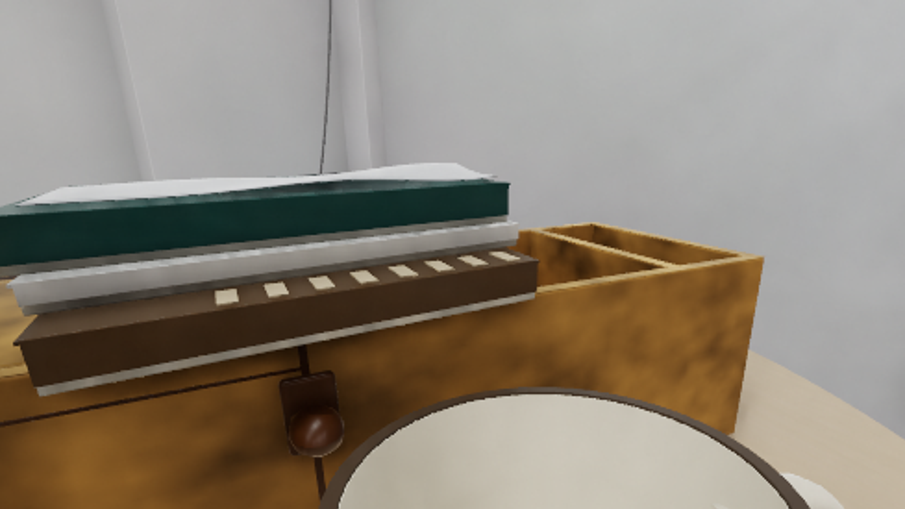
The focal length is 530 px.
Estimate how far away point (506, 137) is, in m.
1.426
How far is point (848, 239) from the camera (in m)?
1.004
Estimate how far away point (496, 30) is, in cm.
135.5
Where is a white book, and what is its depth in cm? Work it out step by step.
Pixel: (197, 273)
Edges: (15, 296), (516, 240)
Apparent size = √((516 - 15)² + (296 - 240)²) = 504 px
Real size ≈ 13.9 cm
Distance = focal length × real size / apparent size = 530 × 13.9 / 504 = 14.6 cm
